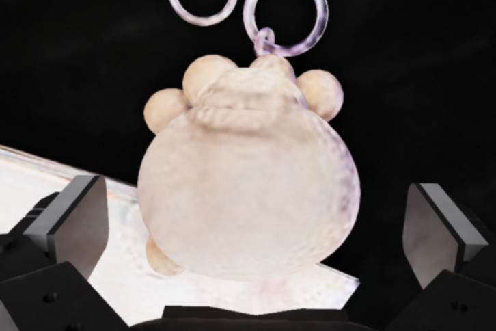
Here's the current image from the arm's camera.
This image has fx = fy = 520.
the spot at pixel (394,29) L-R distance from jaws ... right by 4.7 centimeters
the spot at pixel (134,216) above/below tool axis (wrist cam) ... down by 2.0 centimeters
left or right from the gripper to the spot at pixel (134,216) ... left
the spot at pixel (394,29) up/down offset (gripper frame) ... up by 4.6 centimeters
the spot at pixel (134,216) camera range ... 18.9 centimeters
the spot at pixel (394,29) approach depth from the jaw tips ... 4.0 centimeters
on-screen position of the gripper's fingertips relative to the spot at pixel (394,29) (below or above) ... below
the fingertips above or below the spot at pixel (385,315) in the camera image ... above
